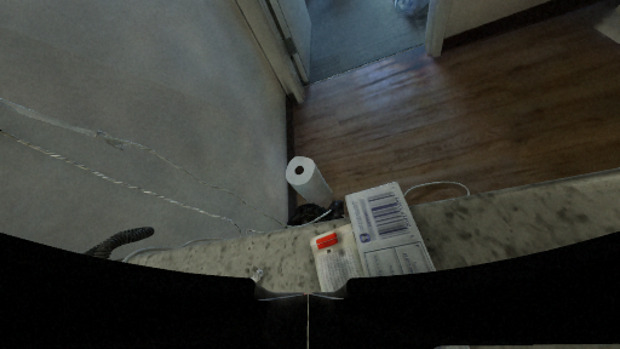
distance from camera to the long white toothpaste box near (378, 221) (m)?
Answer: 0.117 metres.
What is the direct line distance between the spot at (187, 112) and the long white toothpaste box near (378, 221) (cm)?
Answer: 59.6 centimetres.
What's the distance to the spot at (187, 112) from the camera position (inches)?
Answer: 21.4 inches.
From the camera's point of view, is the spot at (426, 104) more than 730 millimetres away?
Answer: Yep.
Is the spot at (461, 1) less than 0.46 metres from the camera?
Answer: Nope.
